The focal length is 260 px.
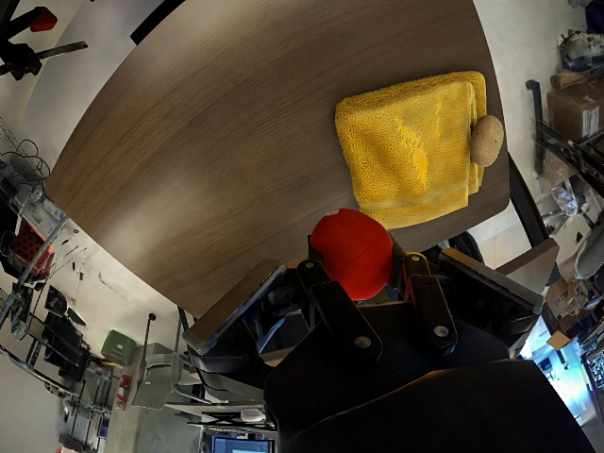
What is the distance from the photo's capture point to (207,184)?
11.89 inches

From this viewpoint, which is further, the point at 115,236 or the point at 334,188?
the point at 115,236

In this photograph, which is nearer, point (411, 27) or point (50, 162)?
point (411, 27)

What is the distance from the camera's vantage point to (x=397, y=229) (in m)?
0.359

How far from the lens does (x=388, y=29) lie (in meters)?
0.194

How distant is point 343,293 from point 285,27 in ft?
0.767

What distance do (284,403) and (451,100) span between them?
0.945ft

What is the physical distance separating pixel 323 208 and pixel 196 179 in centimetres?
16.1

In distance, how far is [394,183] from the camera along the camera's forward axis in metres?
0.292

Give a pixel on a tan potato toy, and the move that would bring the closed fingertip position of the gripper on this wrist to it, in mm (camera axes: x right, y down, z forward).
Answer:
(492, 142), offset (170, -101, 46)

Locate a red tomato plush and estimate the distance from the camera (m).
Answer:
[355,268], 0.129 m

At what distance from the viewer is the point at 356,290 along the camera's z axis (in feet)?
0.442

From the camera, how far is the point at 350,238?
0.132 meters

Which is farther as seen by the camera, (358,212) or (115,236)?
(115,236)

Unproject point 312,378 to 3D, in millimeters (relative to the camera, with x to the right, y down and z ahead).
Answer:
(3, 42, 65)

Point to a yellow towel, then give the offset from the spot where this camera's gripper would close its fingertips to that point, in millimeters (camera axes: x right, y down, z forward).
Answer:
(421,147), offset (100, -99, 88)

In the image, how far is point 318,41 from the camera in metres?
0.204

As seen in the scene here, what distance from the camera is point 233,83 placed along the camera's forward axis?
0.228m

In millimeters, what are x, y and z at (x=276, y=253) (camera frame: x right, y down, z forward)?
(-38, 39, 381)

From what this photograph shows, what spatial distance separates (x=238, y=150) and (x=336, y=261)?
0.197 meters
